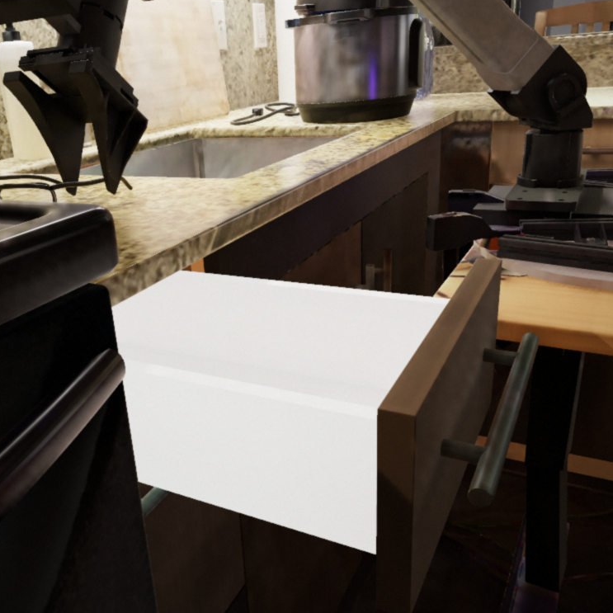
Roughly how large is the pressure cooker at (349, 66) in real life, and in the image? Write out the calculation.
Actual size ≈ 24.0 cm
Edge pixels: (294, 71), (423, 60)
Apparent size = √((423 − 294)² + (71 − 60)²) = 129 px
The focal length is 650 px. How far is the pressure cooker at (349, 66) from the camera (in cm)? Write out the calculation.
Distance = focal length × actual size / apparent size = 650 × 24.0 / 129 = 120.9 cm
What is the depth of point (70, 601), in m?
0.337
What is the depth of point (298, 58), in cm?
124.1
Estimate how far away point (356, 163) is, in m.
0.826
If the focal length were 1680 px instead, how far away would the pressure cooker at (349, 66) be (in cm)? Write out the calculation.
Distance = focal length × actual size / apparent size = 1680 × 24.0 / 129 = 312.6 cm
